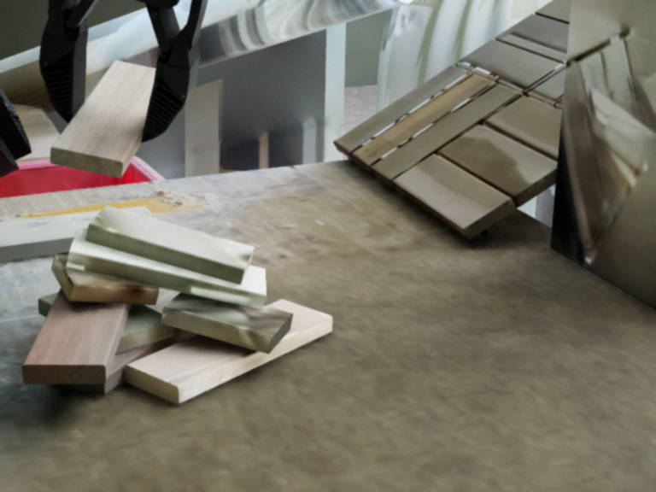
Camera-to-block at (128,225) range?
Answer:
The depth is 31.8 inches.
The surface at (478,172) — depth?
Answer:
About 41.8 inches from the camera.
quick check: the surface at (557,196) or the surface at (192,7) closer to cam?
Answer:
Pretty sure it's the surface at (192,7).
